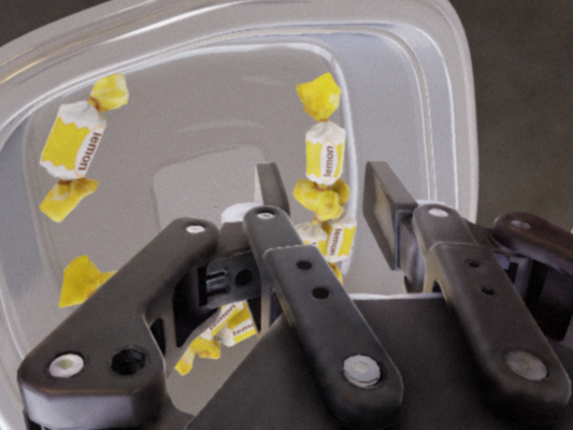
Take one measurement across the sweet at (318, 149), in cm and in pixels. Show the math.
True span ≈ 5.8 cm
Endpoints: (317, 213), (321, 75)
Span in the image = √((321 - 317)² + (213 - 75)²) = 138 px
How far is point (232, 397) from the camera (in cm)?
7.5
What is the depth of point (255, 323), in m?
0.12
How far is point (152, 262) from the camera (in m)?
0.10
